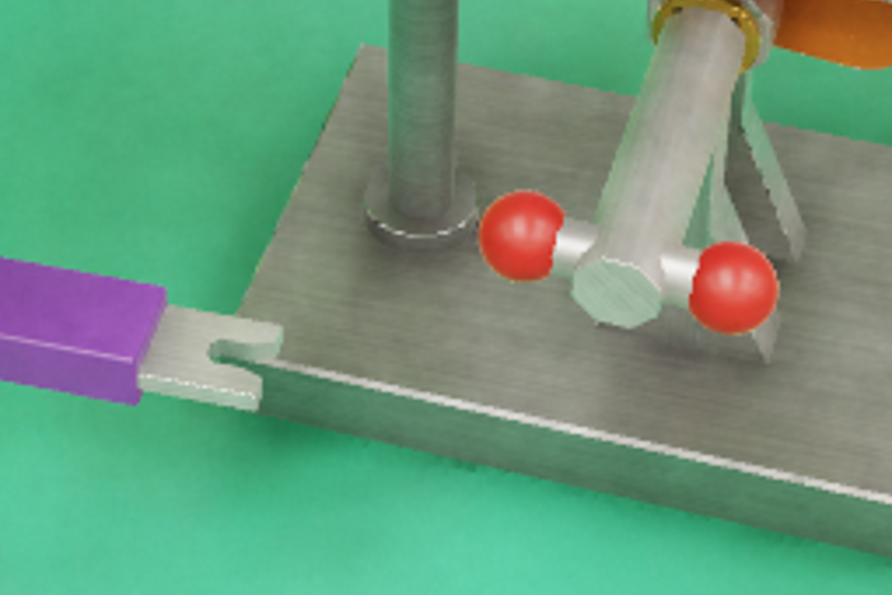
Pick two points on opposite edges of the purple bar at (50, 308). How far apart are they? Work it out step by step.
Physical size ≈ 2.2 cm
Opposite edges: (36, 388), (59, 266)
Size in pixels = √((59 - 36)² + (388 - 266)²) = 124 px
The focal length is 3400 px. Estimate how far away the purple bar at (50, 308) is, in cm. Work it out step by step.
Distance = focal length · physical size / size in pixels = 3400 · 2.2 / 124 = 60.3 cm
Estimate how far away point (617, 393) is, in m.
0.67
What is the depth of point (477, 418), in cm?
66.9
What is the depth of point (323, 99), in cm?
76.6
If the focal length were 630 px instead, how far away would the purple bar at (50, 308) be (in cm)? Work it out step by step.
Distance = focal length · physical size / size in pixels = 630 · 2.2 / 124 = 11.2 cm
